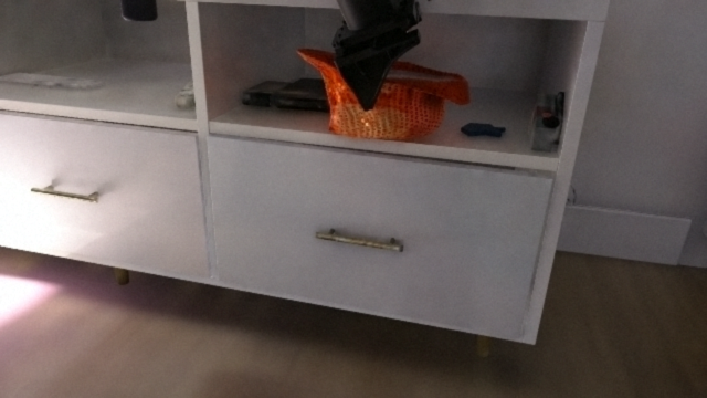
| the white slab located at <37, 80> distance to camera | 98.8 centimetres |
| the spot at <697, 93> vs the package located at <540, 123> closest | the package located at <540, 123> |
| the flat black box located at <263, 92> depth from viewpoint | 87.8 centimetres |
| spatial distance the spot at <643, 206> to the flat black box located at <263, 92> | 91.6 centimetres |
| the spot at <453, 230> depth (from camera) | 74.5 centimetres |
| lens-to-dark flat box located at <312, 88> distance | 91.4 centimetres |
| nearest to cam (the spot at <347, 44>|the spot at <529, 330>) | the spot at <347, 44> |
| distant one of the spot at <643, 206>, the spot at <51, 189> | the spot at <643, 206> |
